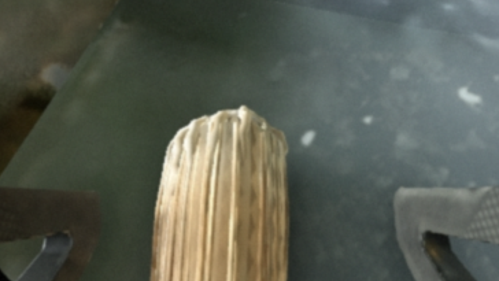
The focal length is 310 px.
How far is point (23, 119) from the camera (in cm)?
30.3
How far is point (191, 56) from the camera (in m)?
0.149
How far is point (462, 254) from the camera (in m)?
0.110
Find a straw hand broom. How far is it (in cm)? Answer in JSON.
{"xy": [229, 167], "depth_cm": 8.2}
